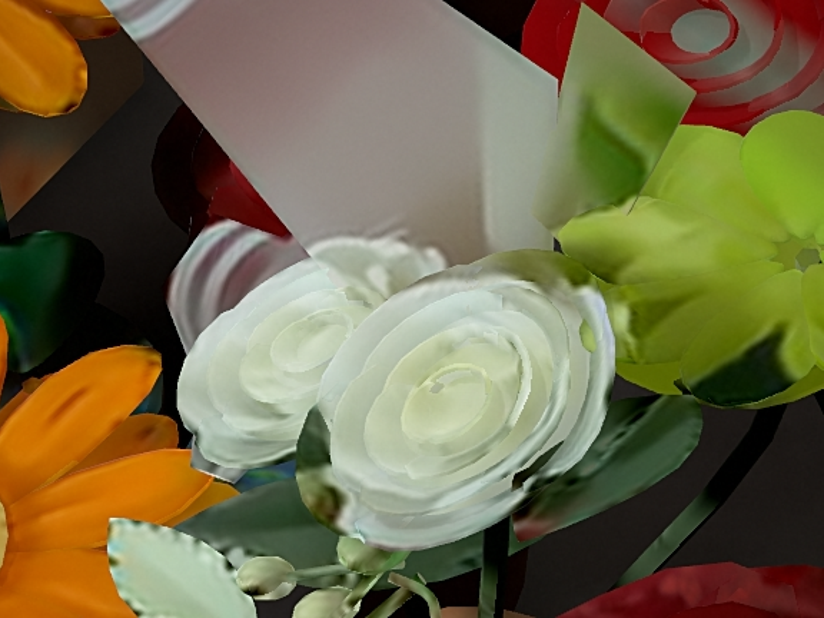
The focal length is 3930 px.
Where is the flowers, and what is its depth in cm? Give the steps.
Location: (628, 126)
Edge pixels: (558, 119), (666, 145)
Size in pixels = √((666 − 558)² + (145 − 119)²) = 111 px
True size ≈ 1.7 cm
Distance from the camera = focal length × true size ÷ size in pixels = 3930 × 1.7 ÷ 111 = 60.2 cm
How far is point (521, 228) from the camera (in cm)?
57.1
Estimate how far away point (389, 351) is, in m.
0.546
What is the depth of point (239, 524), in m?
0.588
